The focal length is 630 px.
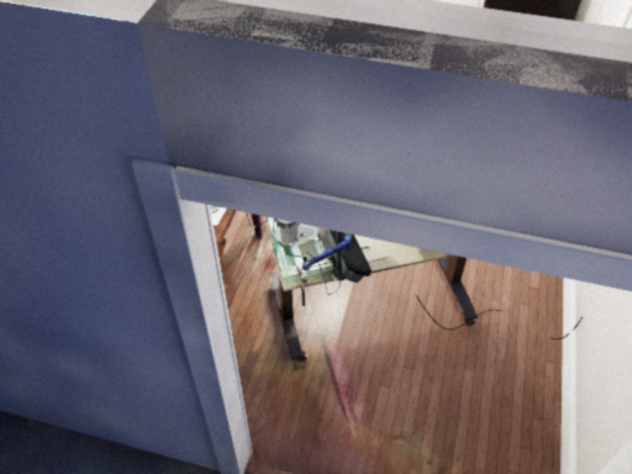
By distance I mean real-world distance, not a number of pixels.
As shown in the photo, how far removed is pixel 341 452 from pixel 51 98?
2.481 metres

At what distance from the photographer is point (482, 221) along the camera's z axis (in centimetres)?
146.8

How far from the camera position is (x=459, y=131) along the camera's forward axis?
4.251 ft

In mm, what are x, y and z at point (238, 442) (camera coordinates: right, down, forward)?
(-368, 980, 3015)

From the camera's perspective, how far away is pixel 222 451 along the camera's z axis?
300.5 cm

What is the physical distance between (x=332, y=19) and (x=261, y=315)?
279.5 centimetres

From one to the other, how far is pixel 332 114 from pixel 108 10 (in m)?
0.590

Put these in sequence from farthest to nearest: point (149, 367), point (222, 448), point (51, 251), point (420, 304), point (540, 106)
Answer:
1. point (420, 304)
2. point (222, 448)
3. point (149, 367)
4. point (51, 251)
5. point (540, 106)

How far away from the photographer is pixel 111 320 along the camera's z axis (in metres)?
2.334

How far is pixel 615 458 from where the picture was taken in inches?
93.78

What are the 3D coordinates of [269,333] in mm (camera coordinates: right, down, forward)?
(-281, 589, 3839)

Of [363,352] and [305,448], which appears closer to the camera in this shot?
[305,448]

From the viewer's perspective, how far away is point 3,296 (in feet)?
7.961

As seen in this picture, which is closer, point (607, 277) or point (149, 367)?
point (607, 277)

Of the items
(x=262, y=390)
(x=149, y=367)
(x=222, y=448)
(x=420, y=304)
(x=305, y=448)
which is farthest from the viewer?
(x=420, y=304)

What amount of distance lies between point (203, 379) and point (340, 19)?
63.20 inches

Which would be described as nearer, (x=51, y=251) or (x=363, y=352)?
(x=51, y=251)

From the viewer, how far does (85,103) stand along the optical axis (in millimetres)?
1520

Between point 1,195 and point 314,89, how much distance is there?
1133 mm

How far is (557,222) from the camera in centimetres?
141.1

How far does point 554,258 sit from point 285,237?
185.4cm

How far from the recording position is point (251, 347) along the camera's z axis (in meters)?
3.777

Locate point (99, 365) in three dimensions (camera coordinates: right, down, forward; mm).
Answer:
(-918, 547, 2680)
